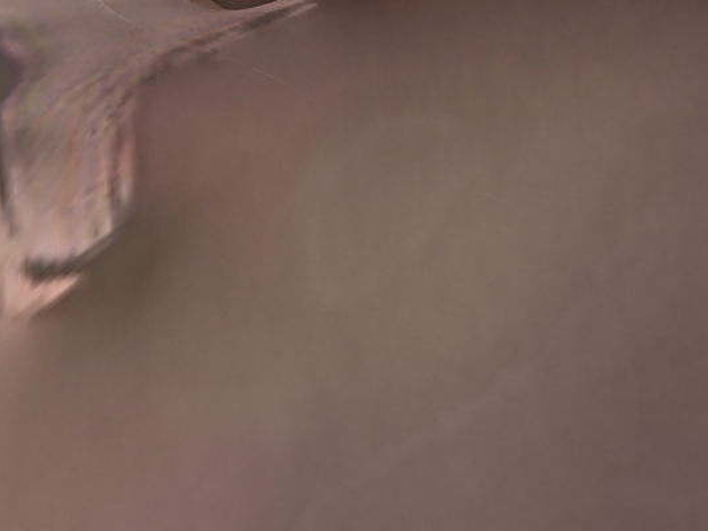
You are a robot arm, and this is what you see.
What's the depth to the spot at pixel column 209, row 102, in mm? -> 183 mm
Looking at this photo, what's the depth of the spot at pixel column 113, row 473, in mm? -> 172 mm
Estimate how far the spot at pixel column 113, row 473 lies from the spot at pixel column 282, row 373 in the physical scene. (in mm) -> 39 mm
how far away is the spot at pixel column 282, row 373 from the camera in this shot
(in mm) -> 176 mm
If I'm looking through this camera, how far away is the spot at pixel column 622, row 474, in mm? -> 177 mm
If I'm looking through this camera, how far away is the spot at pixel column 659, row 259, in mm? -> 184 mm
